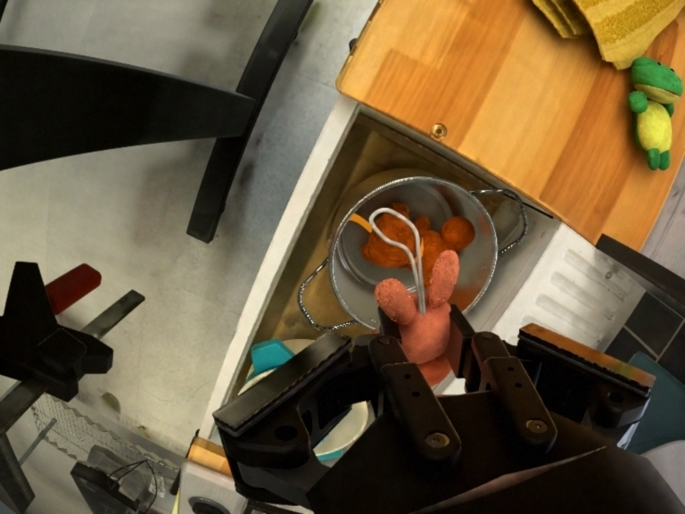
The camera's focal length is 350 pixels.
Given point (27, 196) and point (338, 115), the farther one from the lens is point (27, 196).
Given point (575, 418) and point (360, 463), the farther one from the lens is point (575, 418).
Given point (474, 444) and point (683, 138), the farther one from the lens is point (683, 138).
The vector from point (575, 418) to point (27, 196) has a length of 1345 millimetres.
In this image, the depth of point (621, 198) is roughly 187 millimetres.
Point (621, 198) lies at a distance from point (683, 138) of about 88 millimetres.
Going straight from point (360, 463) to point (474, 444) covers 29 millimetres.
